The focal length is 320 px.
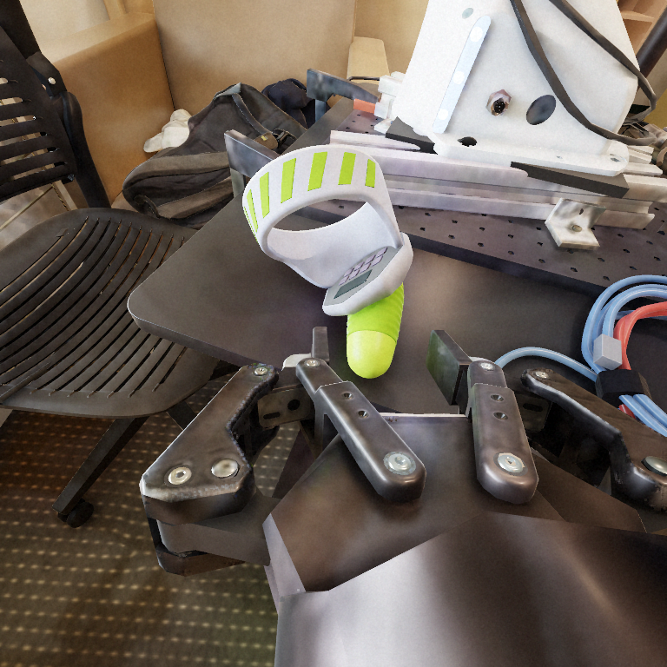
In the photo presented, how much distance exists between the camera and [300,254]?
0.233m

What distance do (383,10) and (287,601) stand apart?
147.2 centimetres

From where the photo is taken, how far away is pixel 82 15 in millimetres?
970

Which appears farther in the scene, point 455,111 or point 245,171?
point 245,171

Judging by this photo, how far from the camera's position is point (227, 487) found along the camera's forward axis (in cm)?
7.1

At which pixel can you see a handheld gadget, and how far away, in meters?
(359, 285), 0.192 meters

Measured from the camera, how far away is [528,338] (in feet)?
0.766

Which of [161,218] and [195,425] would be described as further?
[161,218]

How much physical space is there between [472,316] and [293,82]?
1.069 m

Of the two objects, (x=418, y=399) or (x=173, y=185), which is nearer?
(x=418, y=399)

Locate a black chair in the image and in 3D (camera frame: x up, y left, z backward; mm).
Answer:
(113, 327), at (10, 388, -571)

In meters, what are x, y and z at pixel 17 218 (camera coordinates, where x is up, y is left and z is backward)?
(0.250, 0.686, -0.705)

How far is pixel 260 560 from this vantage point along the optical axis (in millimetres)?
71

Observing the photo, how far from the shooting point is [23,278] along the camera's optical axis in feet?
1.958

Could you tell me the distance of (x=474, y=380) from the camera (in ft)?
0.375

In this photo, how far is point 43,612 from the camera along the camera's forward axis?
0.633m

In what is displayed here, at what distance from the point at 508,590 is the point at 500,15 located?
32.9 cm

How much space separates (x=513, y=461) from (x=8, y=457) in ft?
3.654

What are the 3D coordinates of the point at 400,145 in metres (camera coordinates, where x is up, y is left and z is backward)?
(0.167, -0.060, -0.288)
